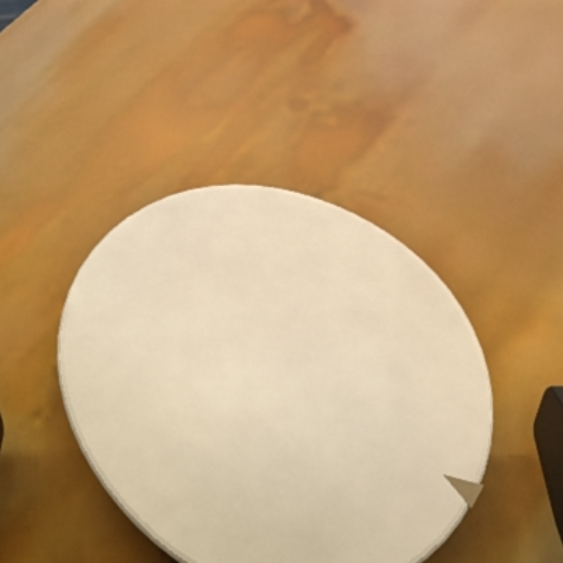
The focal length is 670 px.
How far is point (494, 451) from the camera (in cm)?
11.2
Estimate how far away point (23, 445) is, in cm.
11.2
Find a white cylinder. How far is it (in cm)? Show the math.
Pixel: (300, 335)
Edges: (59, 373), (488, 373)
Span in the image = 488 − 59 = 429 px
Actual span ≈ 6.1 cm
Distance from the camera = focal length × actual span / span in the image = 670 × 6.1 / 429 = 9.5 cm
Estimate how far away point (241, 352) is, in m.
0.097
